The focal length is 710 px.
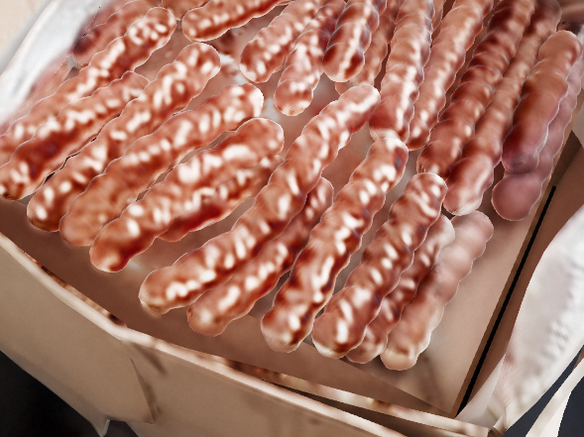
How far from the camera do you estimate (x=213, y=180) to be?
0.924 feet

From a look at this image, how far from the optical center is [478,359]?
398 mm

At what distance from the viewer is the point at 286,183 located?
0.28 metres

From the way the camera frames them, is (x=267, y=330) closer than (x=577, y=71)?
Yes

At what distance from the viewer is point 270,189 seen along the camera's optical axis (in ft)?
0.90

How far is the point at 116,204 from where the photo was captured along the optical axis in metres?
0.28

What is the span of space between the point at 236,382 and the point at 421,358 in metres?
0.09

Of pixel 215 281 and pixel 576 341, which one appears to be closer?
pixel 576 341

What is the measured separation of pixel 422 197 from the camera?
0.28 meters

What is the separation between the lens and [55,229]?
0.28 metres

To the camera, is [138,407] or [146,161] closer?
[138,407]

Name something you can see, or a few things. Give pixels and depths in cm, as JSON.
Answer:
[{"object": "reddish-brown ridged stick", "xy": [406, 88], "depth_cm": 30.2}]

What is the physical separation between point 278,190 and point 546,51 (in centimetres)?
14.7

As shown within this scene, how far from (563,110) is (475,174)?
2.51 inches

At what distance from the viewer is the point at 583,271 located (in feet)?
0.73

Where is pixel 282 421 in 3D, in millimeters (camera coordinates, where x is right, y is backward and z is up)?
(-3, -220, -64)

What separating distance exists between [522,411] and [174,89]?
7.69 inches

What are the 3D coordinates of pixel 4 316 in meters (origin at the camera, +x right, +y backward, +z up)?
(-0.120, -0.296, -0.041)
